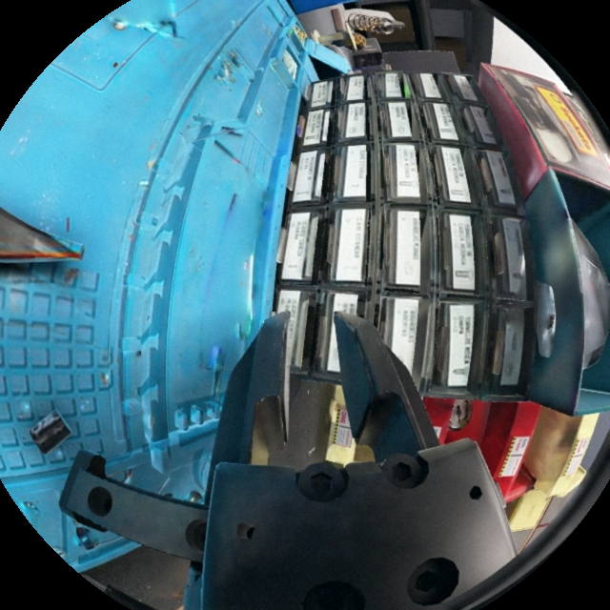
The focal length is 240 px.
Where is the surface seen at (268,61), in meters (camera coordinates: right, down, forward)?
(-0.027, -0.181, 0.113)

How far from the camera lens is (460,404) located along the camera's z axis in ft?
0.670

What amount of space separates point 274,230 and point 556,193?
0.166 metres

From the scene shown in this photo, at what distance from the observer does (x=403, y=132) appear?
5.10 inches

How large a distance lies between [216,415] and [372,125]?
20.9cm

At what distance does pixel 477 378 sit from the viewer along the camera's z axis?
0.099 m

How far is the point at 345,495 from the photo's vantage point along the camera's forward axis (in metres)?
0.020

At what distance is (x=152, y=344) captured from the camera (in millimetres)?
73

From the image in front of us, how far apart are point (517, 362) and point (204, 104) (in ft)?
0.689

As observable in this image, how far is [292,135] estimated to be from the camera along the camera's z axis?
0.148 m

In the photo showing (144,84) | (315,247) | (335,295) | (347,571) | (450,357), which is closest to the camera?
(347,571)

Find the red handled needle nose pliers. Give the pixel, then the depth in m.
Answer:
(38, 247), 0.031 m

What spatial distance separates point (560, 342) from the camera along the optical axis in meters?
0.070

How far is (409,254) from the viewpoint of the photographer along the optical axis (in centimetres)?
12.2

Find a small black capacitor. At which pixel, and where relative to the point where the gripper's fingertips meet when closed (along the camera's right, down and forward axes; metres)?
(60, 423), offset (-0.071, 0.028, -0.067)

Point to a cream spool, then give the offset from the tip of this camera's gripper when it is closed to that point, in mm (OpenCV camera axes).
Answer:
(338,36), offset (45, -390, 86)

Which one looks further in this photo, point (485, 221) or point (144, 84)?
point (485, 221)

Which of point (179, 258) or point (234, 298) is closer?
point (179, 258)

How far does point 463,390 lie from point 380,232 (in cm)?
9.8

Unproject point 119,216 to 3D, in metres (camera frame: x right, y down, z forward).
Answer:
(-0.063, -0.030, 0.061)
